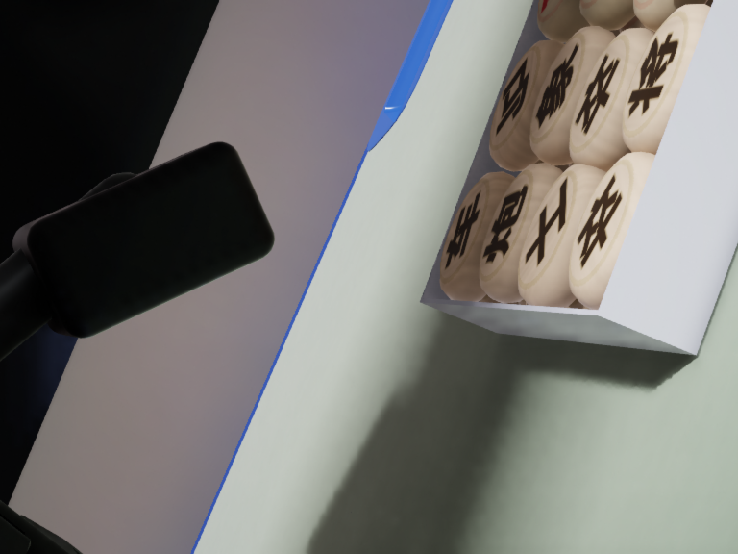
- Give me the depth of the spot at column 102, row 218. In centimetres, please. Just the number.
= 42.8
- Give me the depth of the spot at column 42, row 235. In centimetres, please. Just the number.
= 42.6
- Give me the depth of the spot at column 503, row 322. In centimetres, please. Just the number.
= 45.0
- Give me the depth of the spot at column 581, row 257. In centimetres, please. Just the number.
= 38.6
- Give me the depth of the spot at column 171, row 227. In centimetres, please. Just the number.
= 43.1
- Give me the depth of the spot at column 158, row 223. In centimetres, please. Just the number.
= 43.0
